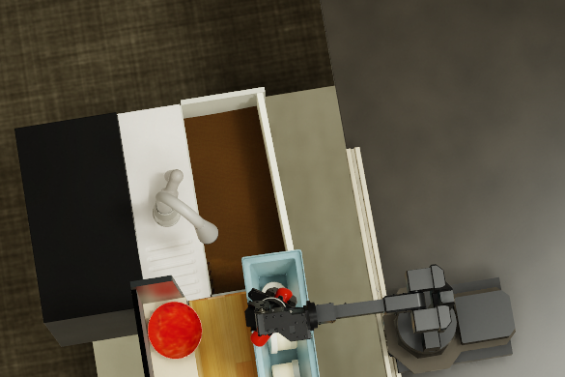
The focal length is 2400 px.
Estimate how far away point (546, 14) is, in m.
4.363
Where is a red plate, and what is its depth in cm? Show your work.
Pixel: (172, 318)
Opposite edges: (174, 301), (174, 359)
Apparent size = 359 - 301 = 58 px
Physical size ≈ 9.9 cm
Depth = focal length · physical size / apparent size = 2400 · 9.9 / 58 = 409.7 cm
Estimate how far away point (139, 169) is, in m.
4.277
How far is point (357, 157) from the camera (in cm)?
429.6
